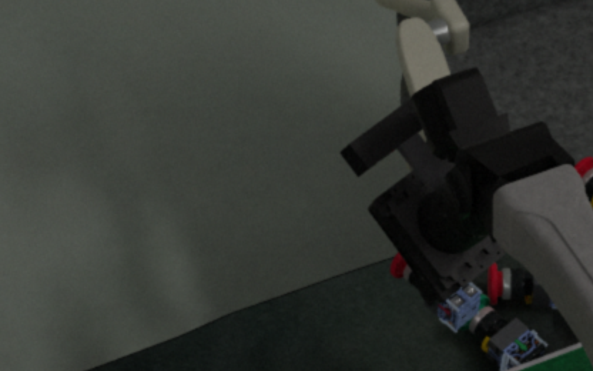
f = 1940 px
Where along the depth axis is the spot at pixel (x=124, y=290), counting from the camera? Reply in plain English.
The spot at pixel (x=124, y=290) sits about 2.77 m away.
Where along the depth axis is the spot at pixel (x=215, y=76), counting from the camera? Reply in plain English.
The spot at pixel (x=215, y=76) sits about 3.03 m away.
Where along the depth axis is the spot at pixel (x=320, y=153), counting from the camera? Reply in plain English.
The spot at pixel (x=320, y=153) sits about 2.92 m away.
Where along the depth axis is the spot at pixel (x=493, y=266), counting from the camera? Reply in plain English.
The spot at pixel (x=493, y=266) sits about 1.78 m away.
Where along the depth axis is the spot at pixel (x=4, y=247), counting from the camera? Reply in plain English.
The spot at pixel (x=4, y=247) sits about 2.83 m away.
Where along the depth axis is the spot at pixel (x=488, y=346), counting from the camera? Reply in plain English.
The spot at pixel (x=488, y=346) sits about 1.75 m away.
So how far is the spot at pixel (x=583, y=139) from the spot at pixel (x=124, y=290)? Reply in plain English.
My estimate is 0.78 m.
